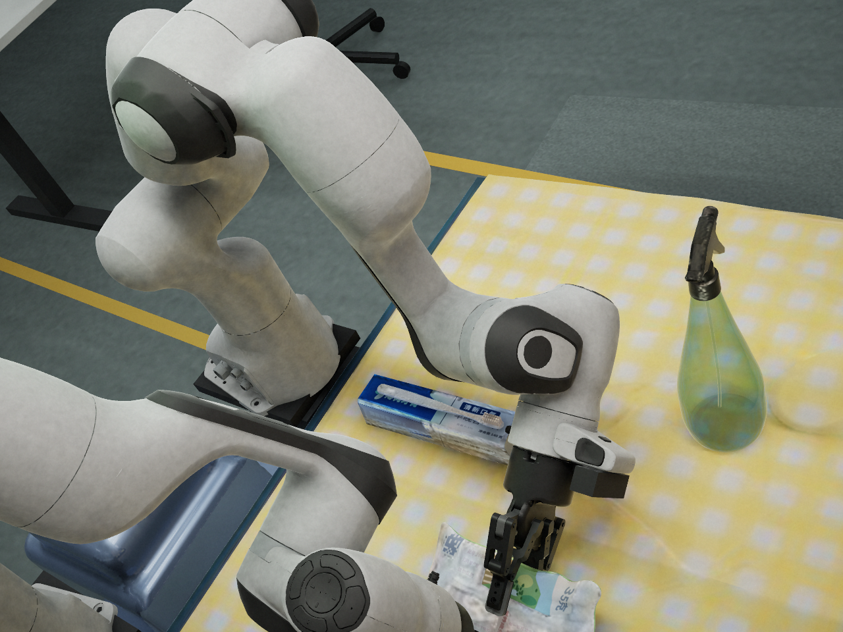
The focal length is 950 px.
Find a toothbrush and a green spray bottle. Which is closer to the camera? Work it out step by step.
Toothbrush: at (382, 388), depth ≈ 126.9 cm
Green spray bottle: at (718, 356), depth ≈ 100.0 cm
Compare the depths: 100.0 < 126.9
Closer to the camera: green spray bottle
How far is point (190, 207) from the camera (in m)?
1.119
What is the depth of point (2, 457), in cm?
64.9
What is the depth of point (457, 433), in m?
1.193
